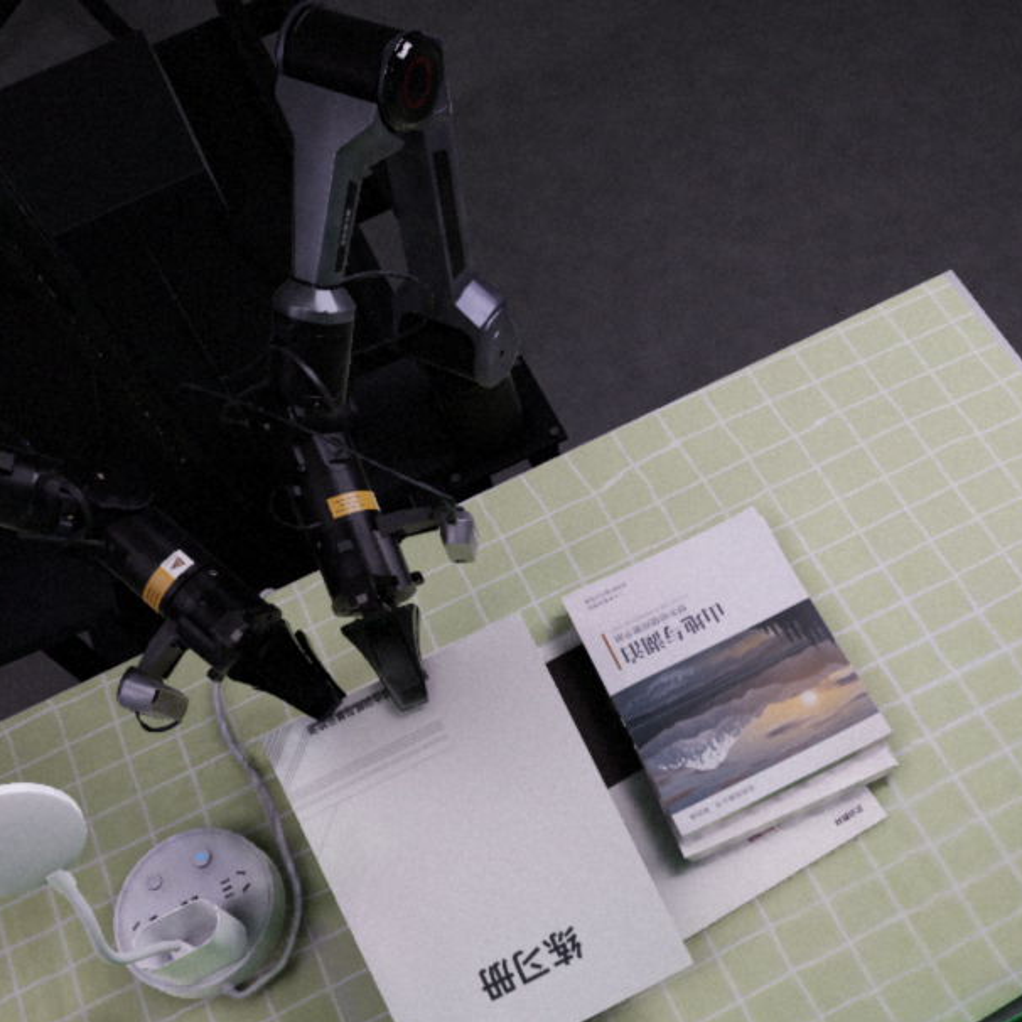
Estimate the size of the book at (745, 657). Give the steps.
True span ≈ 18.6 cm
Endpoints: (622, 721), (822, 619)
Apparent span = √((822 - 622)² + (721 - 619)²) = 225 px
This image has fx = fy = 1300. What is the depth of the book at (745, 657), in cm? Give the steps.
Distance = focal length × true span / apparent span = 1300 × 18.6 / 225 = 107.5 cm
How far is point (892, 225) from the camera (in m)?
2.25
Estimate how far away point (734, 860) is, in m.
1.03
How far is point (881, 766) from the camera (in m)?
1.03
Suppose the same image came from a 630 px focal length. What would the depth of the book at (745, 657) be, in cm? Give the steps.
Distance = focal length × true span / apparent span = 630 × 18.6 / 225 = 52.1 cm
